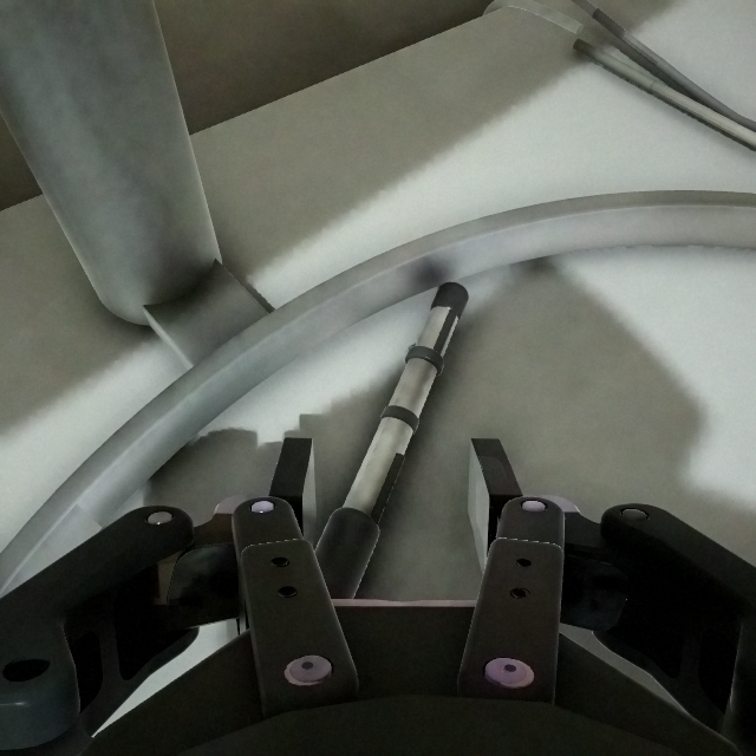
- wrist image vertical delta from the tool axis to the spot at pixel <242, 77> (centimetres; use signs: + is down): -11.2
- the cable seen at <605, 19> up/down from approach axis (gripper frame) (centimetres; use signs: + is down): -13.3
- the spot at pixel <242, 77> offset left or right of the jaws (centimetres; positive means left): 5.9
- fingertips to the spot at pixel <662, 391> (centimetres): 9.2
- the spot at pixel <196, 504> in-plane fingertip correction (centimetres; count left and down as positive): 5.5, 1.4
- end effector to the cable seen at <605, 19> axial (centimetres): 14.7
- the cable seen at <605, 19> lateral side relative to the gripper: right
